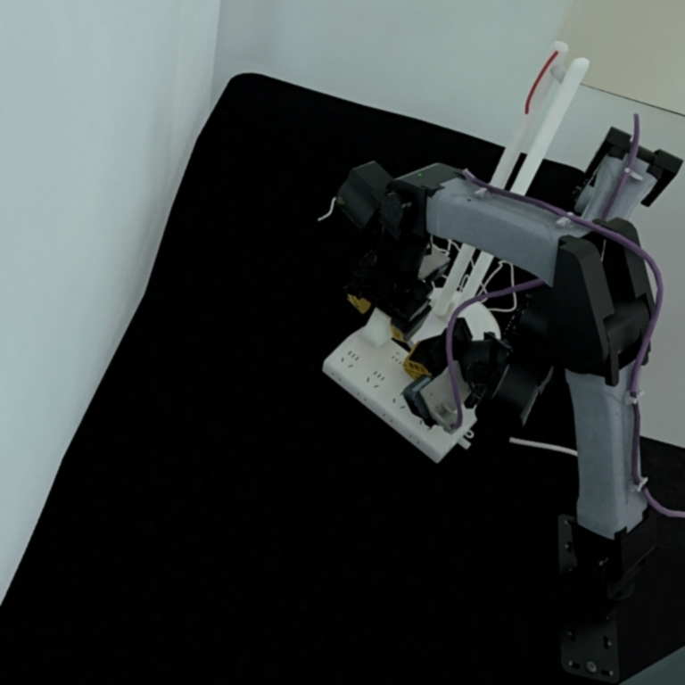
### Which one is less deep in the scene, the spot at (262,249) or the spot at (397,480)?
Checking the spot at (262,249) against the spot at (397,480), the one with less depth is the spot at (397,480).

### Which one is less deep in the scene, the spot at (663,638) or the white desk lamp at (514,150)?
Checking the spot at (663,638) against the white desk lamp at (514,150), the one with less depth is the white desk lamp at (514,150).

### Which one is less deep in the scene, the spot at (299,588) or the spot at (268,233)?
Checking the spot at (299,588) against the spot at (268,233), the one with less depth is the spot at (299,588).

